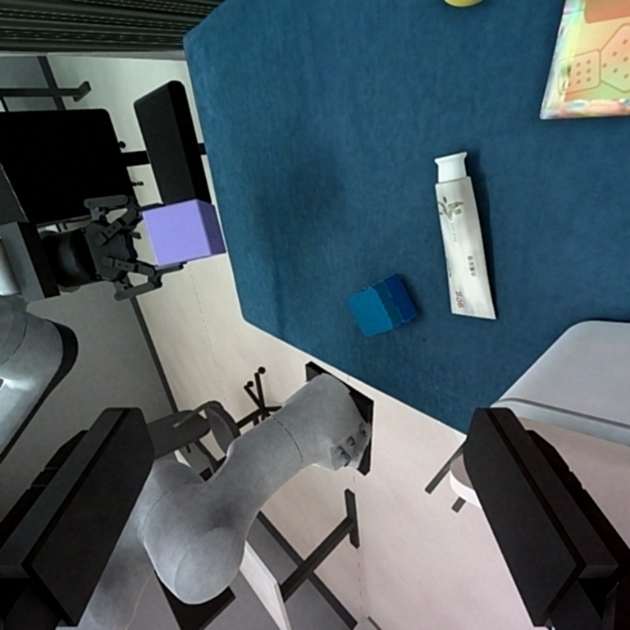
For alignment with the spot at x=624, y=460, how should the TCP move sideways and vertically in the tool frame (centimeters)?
Right by 17.8 centimeters and down by 9.6 centimeters
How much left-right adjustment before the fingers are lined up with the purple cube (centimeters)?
Left by 17.6 centimeters
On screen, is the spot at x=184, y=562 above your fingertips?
No
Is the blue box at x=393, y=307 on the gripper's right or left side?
Right
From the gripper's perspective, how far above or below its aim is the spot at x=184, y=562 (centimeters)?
Down by 38.4 centimeters
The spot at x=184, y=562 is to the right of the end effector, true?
No
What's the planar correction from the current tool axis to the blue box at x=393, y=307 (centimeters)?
Right by 10.6 centimeters and down by 14.1 centimeters
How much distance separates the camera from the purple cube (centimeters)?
Approx. 43.3 centimeters
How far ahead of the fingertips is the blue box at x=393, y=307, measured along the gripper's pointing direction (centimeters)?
Approx. 33.6 centimeters
